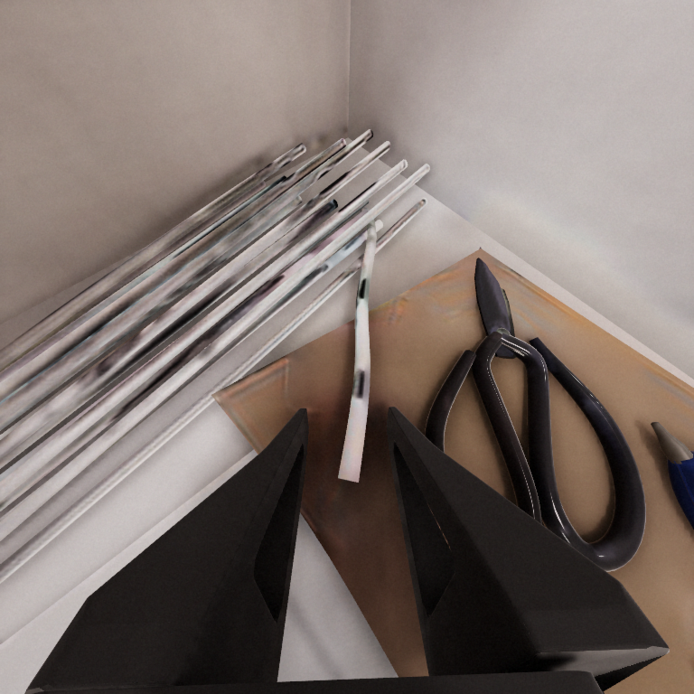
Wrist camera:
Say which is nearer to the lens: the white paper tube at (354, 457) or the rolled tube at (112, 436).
white paper tube
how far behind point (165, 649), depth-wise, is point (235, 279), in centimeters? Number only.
12.0
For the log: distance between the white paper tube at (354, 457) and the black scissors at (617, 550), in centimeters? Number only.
10.7
